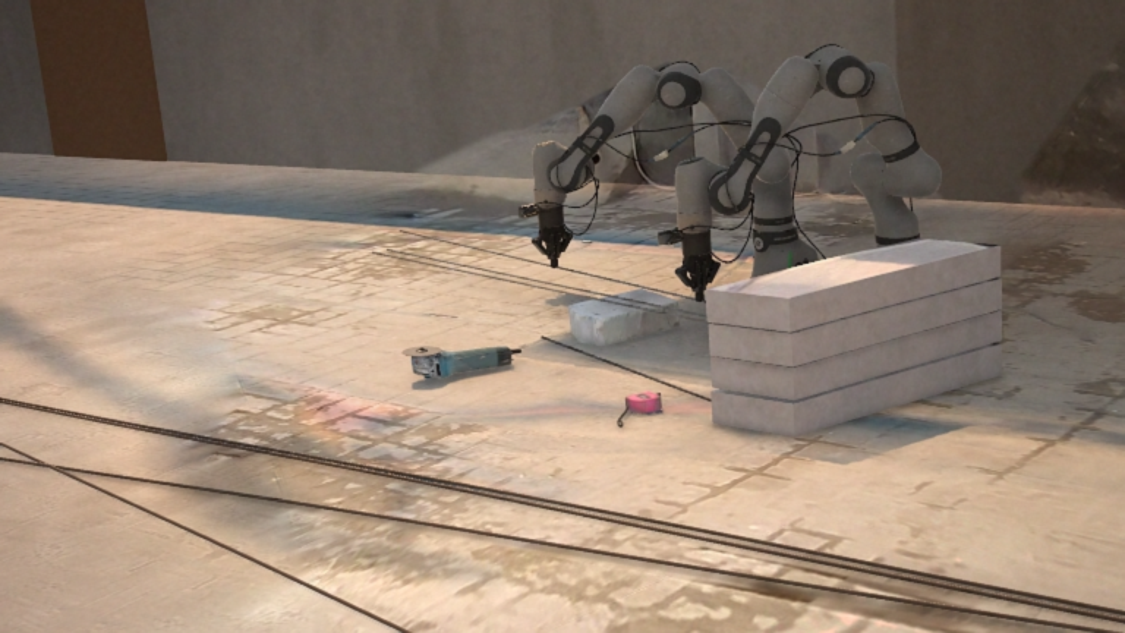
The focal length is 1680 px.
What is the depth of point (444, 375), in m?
4.140
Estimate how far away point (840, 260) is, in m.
3.689
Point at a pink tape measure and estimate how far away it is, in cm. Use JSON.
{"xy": [643, 402], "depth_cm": 374.2}
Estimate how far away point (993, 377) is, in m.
3.785
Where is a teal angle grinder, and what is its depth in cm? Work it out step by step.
Position in the image: (424, 359)
Endpoints: (411, 361), (511, 361)
Size in the image = 511 - 411 = 100 px
Real size ≈ 25.3 cm
Distance from the camera = focal length * real size / size in the image = 1680 * 25.3 / 100 = 425.0 cm
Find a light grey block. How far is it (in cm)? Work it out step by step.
Position in the image: (598, 318)
Endpoints: (570, 323), (679, 323)
Size in the image = 679 - 570 = 109 px
Real size ≈ 28.8 cm
Distance from the camera = focal length * real size / size in the image = 1680 * 28.8 / 109 = 443.9 cm
